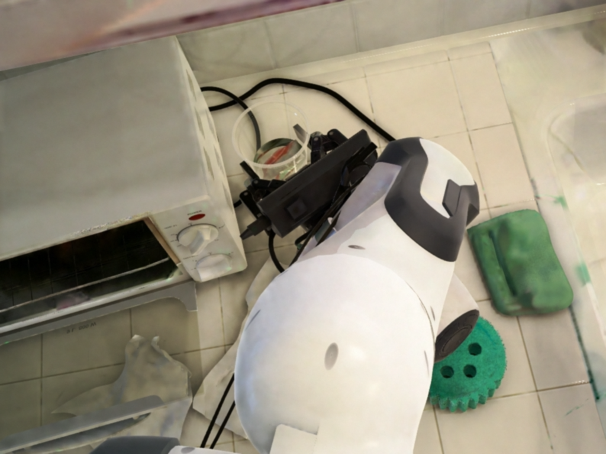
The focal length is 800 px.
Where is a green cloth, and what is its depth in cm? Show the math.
Pixel: (522, 277)
Endpoints: (501, 215), (539, 313)
Apparent size = √((539 - 501)² + (313 - 215)²) = 105 px
True size ≈ 12.2 cm
Depth = focal length · true size / apparent size = 800 · 12.2 / 105 = 93.0 cm
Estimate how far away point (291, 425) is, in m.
0.369
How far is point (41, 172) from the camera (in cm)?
82.8
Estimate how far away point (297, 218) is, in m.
0.794
